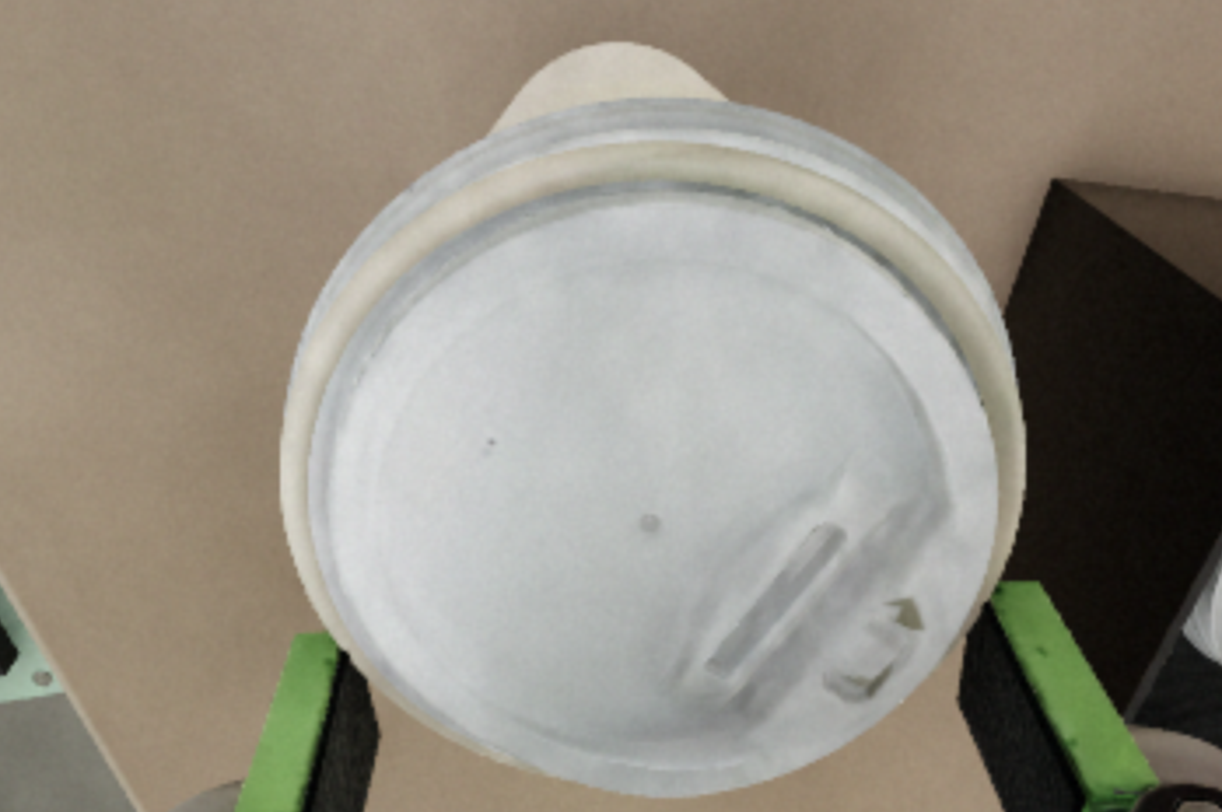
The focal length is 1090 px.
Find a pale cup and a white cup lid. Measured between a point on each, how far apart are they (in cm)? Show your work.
Pale cup: at (558, 166), depth ≈ 10.9 cm
White cup lid: at (775, 516), depth ≈ 12.9 cm
Gap across the image ≈ 4.3 cm
Depth gap = 12.9 - 10.9 = 2.0 cm
Total distance = √(gap across the image² + depth gap²) = √(4.3² + 2.0²) = 4.7 cm
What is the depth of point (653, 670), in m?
0.141
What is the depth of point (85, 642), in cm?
44.6
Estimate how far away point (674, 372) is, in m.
0.120
